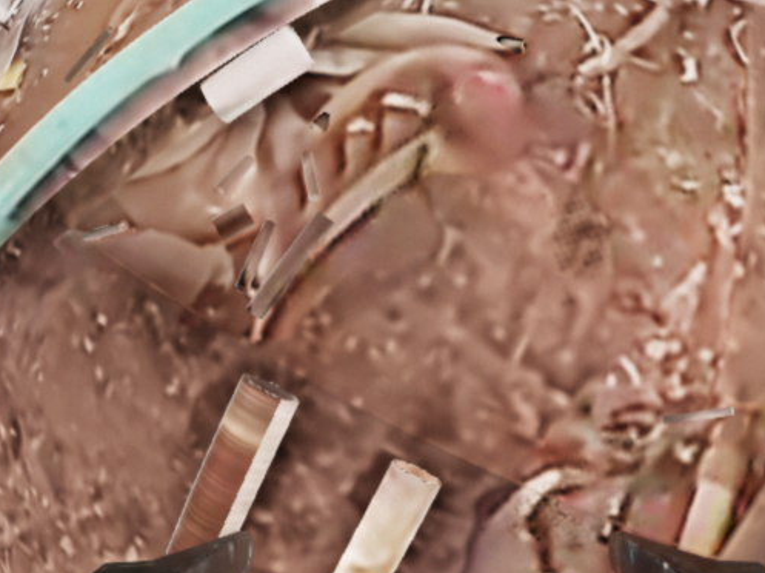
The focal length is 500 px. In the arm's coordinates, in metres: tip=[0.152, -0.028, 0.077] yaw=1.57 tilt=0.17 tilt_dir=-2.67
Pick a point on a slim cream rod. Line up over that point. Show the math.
Slim cream rod: at (391, 527)
Going straight down, the gripper lands at: (446, 479)
Error right in the picture ≈ -0.016 m
Error up in the picture ≈ -0.013 m
Picture right, in the arm's axes = (cos(yaw), sin(yaw)) = (cos(1.57), sin(1.57)) = (0.001, 1.000)
Picture up, in the arm's axes = (-sin(yaw), cos(yaw)) = (-1.000, 0.001)
Move = error right × picture right + error up × picture up = -0.016 × (0.001, 1.000) + (-0.013) × (-1.000, 0.001) = (0.013, -0.016) m
Goal = tip + move = (0.152, -0.028) + (0.013, -0.016) = (0.165, -0.044) m
Length of the move = √(0.013² + (-0.016)²) = 0.021 m
Lined up to begin with (within 0.02 m)? 0.021 ≥ 0.02, so no
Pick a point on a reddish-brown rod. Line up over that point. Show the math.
Reddish-brown rod: at (208, 519)
Going straight down, the gripper lands at: (446, 479)
Error right in the picture ≈ -0.080 m
Error up in the picture ≈ -0.017 m
Picture right, in the arm's axes = (cos(yaw), sin(yaw)) = (cos(1.57), sin(1.57)) = (0.001, 1.000)
Picture up, in the arm's axes = (-sin(yaw), cos(yaw)) = (-1.000, 0.001)
Move = error right × picture right + error up × picture up = -0.080 × (0.001, 1.000) + (-0.017) × (-1.000, 0.001) = (0.017, -0.080) m
Goal = tip + move = (0.152, -0.028) + (0.017, -0.080) = (0.169, -0.108) m
Length of the move = √(0.017² + (-0.080)²) = 0.082 m
Lined up to begin with (within 0.02 m)? 0.082 ≥ 0.02, so no
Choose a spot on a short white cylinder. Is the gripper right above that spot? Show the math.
Short white cylinder: at (237, 77)
Going straight down, the gripper lands at: (446, 479)
Error right in the picture ≈ -0.078 m
Error up in the picture ≈ 0.145 m
Picture right, in the arm's axes = (cos(yaw), sin(yaw)) = (cos(1.57), sin(1.57)) = (0.001, 1.000)
Picture up, in the arm's axes = (-sin(yaw), cos(yaw)) = (-1.000, 0.001)
Move = error right × picture right + error up × picture up = -0.078 × (0.001, 1.000) + 0.145 × (-1.000, 0.001) = (-0.145, -0.078) m
Goal = tip + move = (0.152, -0.028) + (-0.145, -0.078) = (0.007, -0.106) m
Length of the move = √((-0.145)² + (-0.078)²) = 0.165 m
Lined up (within 0.02 m)? 0.165 ≥ 0.02, so no
